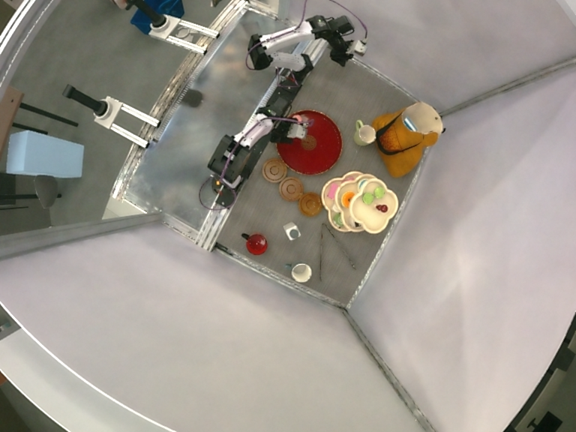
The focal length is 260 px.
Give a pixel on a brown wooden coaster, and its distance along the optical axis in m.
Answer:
(311, 199), 1.163 m

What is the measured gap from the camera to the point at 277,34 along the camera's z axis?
735mm

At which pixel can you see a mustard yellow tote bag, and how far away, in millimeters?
[404,148], 1006 millimeters

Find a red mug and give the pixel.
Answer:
(258, 247)

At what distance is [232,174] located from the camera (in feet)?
2.401

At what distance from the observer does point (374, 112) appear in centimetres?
117.1

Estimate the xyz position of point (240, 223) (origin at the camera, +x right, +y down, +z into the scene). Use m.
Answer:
(-0.213, 0.032, 1.153)

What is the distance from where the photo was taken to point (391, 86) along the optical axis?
1.169m

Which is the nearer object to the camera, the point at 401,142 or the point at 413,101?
the point at 401,142

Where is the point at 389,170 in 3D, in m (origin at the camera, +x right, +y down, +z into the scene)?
(0.489, -0.218, 1.178)

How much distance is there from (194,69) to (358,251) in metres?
1.197

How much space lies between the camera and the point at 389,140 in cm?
102.8

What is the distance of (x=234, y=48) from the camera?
1.090 m

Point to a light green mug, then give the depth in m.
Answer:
(361, 133), 1.164 m

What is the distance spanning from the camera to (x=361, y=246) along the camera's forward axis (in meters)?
1.207

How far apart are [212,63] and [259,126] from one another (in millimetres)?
621

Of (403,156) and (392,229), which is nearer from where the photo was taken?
(403,156)

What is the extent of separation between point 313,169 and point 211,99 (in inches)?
22.96

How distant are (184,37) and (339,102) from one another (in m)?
0.928

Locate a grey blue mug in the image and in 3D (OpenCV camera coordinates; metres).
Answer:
[304, 271], at (0.077, 0.252, 1.173)

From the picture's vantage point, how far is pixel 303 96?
3.733ft

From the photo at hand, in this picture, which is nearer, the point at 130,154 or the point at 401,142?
the point at 401,142
